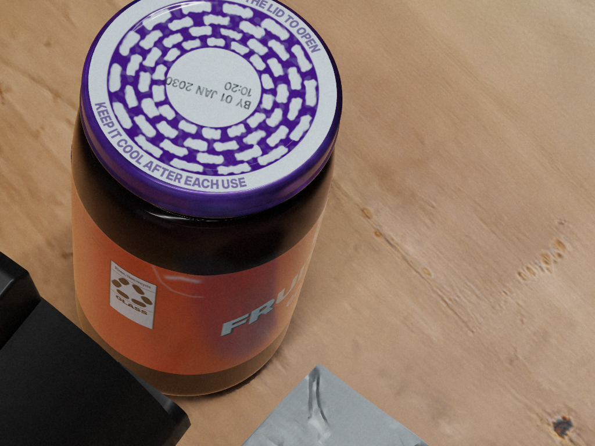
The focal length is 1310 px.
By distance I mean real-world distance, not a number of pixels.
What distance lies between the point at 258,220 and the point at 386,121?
16.8 centimetres

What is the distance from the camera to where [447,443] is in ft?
1.42

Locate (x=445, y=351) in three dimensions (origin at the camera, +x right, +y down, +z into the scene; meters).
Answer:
(0.050, 0.044, 0.449)

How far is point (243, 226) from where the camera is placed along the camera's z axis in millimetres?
331

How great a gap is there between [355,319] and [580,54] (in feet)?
0.49

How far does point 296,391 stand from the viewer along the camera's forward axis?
0.43 m

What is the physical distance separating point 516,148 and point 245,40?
7.16 inches

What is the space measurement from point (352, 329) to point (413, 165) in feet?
0.23

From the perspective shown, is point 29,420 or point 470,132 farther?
point 470,132

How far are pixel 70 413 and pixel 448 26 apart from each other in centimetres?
38.1

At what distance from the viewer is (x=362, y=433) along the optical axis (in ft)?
1.41

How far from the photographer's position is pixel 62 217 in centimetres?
45.3

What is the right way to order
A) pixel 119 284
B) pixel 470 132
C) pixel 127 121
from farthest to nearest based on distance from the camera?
pixel 470 132 > pixel 119 284 > pixel 127 121

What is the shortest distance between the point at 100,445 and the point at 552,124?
36.5 cm

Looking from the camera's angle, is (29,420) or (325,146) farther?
(325,146)

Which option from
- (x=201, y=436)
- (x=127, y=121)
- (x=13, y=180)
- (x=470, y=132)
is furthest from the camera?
(x=470, y=132)

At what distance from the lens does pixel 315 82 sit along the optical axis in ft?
1.09

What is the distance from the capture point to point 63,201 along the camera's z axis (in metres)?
0.46

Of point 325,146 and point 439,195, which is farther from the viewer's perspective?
point 439,195

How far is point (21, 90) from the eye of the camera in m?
0.47

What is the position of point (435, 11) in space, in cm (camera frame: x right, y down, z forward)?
(5.4, -8.3, 51.8)

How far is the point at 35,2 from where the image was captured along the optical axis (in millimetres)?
494

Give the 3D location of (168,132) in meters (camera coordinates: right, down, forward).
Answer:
(-0.032, -0.022, 0.322)
